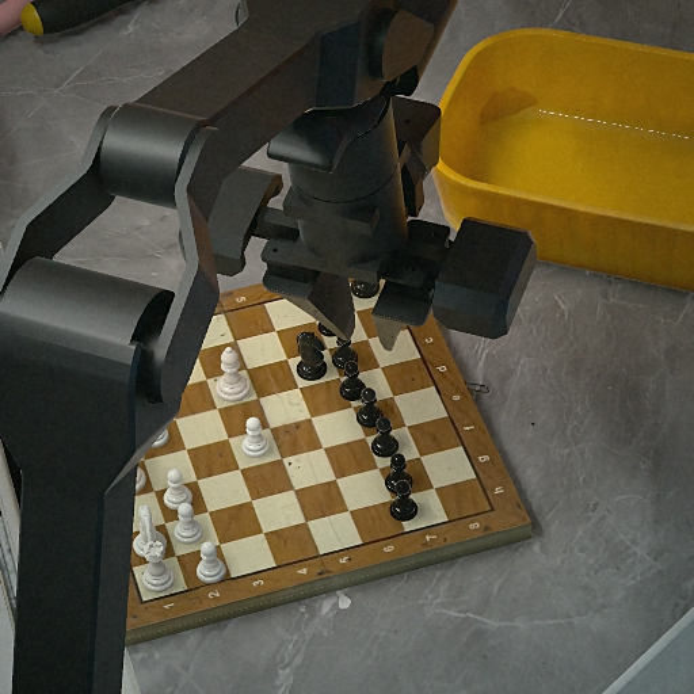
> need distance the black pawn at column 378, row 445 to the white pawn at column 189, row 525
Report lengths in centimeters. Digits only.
12
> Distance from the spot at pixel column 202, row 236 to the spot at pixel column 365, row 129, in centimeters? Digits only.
22
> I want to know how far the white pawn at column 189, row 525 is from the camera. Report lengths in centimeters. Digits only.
140
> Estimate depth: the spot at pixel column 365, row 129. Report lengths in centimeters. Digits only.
123
